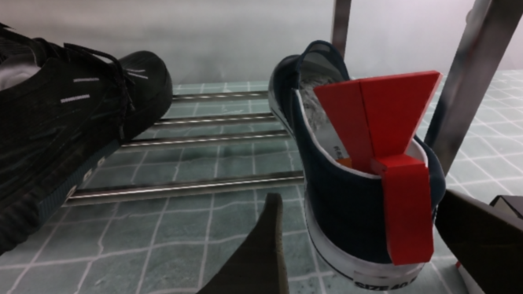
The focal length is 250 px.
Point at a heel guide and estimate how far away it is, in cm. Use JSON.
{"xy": [377, 115], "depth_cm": 9.4}
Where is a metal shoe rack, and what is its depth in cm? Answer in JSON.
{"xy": [472, 68], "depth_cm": 12.8}
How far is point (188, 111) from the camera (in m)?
0.43
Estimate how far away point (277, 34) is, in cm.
50.1
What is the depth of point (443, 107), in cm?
14.4
